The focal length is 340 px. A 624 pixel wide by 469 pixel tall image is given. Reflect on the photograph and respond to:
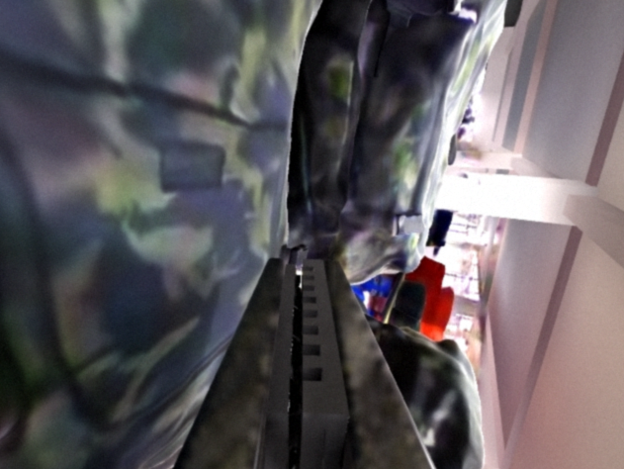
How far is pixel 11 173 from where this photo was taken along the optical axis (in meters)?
0.111

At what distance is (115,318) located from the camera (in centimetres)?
16.8

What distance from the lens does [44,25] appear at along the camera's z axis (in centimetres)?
11.7

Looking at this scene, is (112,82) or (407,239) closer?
(112,82)

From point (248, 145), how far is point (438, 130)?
23.9 centimetres

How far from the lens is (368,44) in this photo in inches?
15.75

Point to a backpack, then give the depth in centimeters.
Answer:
(405, 62), 37.9 centimeters

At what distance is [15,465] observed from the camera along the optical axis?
0.130 metres

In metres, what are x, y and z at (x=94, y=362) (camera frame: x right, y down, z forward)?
(-0.106, 0.062, 0.159)

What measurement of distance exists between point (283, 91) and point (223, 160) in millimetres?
90

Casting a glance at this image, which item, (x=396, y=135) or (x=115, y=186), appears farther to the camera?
(x=396, y=135)

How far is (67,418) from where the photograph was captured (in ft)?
0.489

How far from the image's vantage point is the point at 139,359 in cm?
19.4

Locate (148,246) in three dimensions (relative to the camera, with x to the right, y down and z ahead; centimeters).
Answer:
(-9.2, 0.7, 18.5)

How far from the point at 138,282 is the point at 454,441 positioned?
1.693ft

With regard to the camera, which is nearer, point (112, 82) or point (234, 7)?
point (112, 82)

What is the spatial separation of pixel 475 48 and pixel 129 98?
1.347ft

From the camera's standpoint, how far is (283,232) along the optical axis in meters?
0.366
